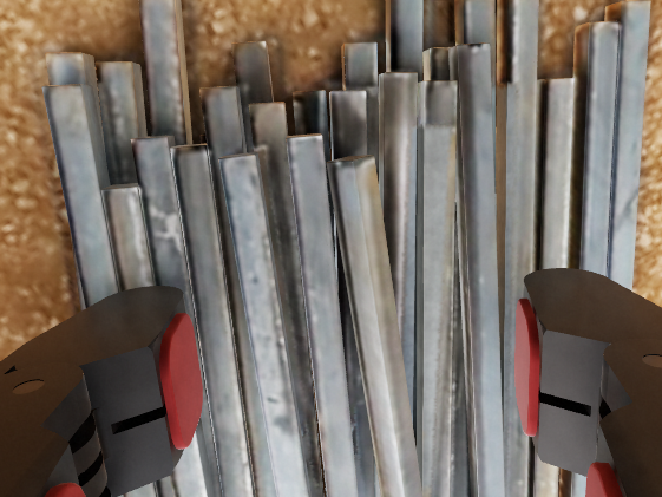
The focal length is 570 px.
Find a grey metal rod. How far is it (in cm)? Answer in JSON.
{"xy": [368, 259], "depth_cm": 18.2}
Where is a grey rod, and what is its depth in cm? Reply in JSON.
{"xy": [172, 275], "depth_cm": 19.0}
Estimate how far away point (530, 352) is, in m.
0.144
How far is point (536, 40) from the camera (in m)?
0.199
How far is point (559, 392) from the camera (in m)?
0.141
